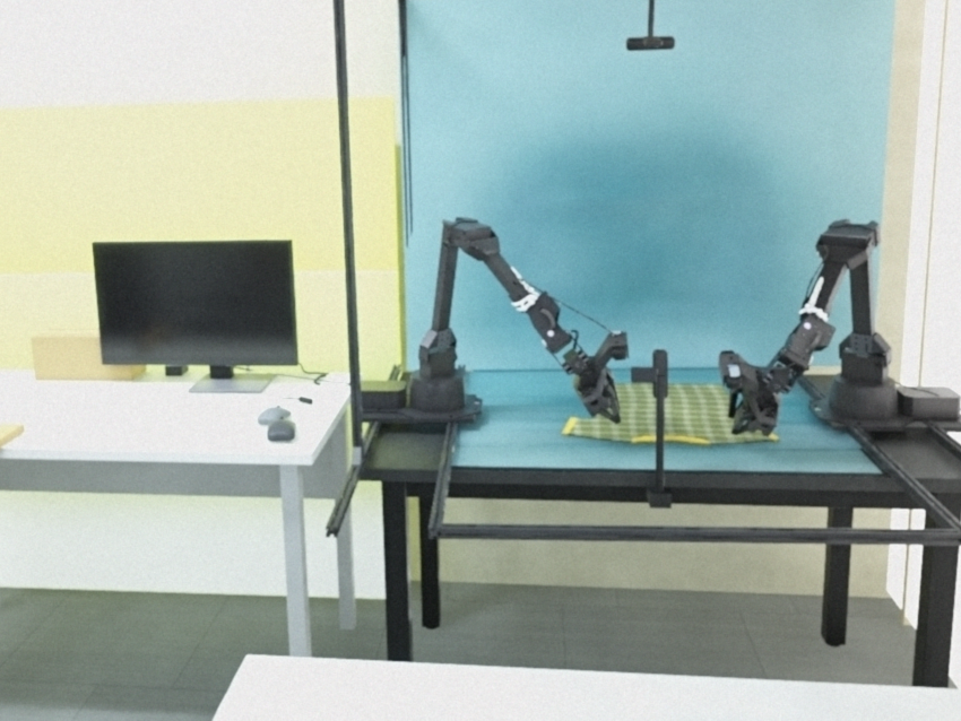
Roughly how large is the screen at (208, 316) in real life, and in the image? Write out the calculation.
Real span ≈ 54.3 cm
Opposite edges: (97, 318), (297, 315)
Span in the image = sqrt((297 - 97)^2 + (318 - 315)^2) = 200 px
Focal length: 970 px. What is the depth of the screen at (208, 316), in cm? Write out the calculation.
Distance from the camera = focal length * real span / span in the image = 970 * 54.3 / 200 = 263.4 cm
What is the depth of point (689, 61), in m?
2.410
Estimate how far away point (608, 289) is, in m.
2.540
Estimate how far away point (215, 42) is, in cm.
277.0
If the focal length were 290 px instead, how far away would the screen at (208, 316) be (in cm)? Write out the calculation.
Distance from the camera = focal length * real span / span in the image = 290 * 54.3 / 200 = 78.7 cm
